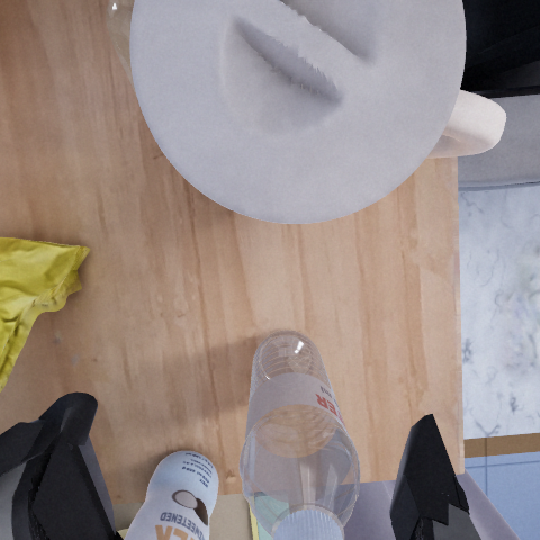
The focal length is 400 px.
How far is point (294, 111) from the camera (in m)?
0.175
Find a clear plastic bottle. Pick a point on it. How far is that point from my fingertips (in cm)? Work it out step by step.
Where the fingertips would meet: at (257, 416), depth: about 12.4 cm
Clear plastic bottle: at (282, 474), depth: about 19.2 cm
Ahead = object depth - fingertip depth = 19.2 - 12.4 = 6.8 cm
Right of the fingertips: about 1.0 cm
Down from the fingertips: about 5.3 cm
Straight-line distance = sqrt(ahead^2 + right^2 + down^2) = sqrt(6.8^2 + 1.0^2 + 5.3^2) = 8.7 cm
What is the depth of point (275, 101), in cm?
17.7
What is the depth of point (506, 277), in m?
1.116
